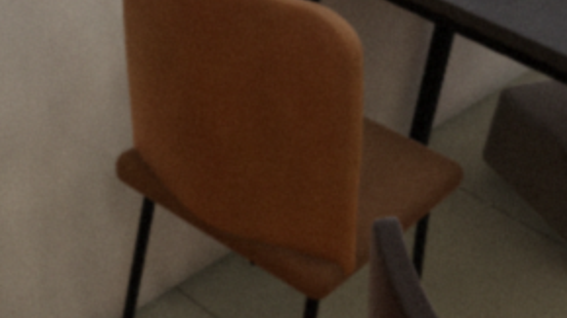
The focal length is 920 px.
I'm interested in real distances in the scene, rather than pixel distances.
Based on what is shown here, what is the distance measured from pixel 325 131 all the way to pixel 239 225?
10.07 inches

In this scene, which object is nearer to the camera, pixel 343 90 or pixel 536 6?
pixel 343 90

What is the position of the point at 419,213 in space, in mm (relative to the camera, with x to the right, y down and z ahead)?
(219, 88, 1483)

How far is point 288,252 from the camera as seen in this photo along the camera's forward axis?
4.374ft

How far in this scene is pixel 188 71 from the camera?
1.228 meters

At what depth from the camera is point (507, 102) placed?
2255 mm

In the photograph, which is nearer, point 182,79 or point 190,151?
point 182,79

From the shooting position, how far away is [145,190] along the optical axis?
4.807 ft

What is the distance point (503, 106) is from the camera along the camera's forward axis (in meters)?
2.267

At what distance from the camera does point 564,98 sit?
228.2 centimetres

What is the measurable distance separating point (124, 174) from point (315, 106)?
0.458m

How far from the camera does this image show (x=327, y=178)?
1.222 meters

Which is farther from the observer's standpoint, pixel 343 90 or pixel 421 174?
pixel 421 174

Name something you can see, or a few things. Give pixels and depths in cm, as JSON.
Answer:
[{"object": "brown chair", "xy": [231, 157], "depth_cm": 127.3}]

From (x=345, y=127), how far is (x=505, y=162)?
1230mm

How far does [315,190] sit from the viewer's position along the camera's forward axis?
124.3 cm

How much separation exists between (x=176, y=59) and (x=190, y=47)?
0.042 metres

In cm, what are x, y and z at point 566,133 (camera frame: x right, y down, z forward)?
(65.6, -5.9, 214.2)
